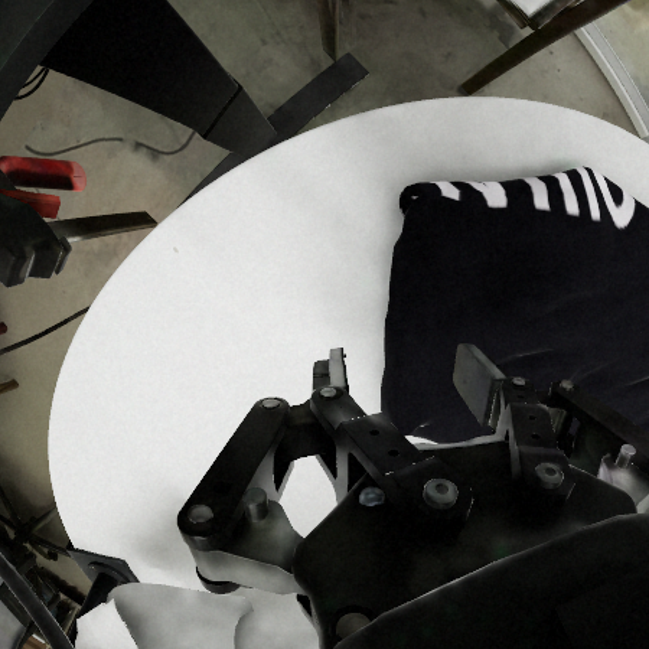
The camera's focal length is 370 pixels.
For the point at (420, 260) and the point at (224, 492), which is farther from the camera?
The point at (420, 260)
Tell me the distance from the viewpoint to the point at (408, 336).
0.194 meters
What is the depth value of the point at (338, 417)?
0.105 meters
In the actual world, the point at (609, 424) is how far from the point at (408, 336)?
0.117 meters
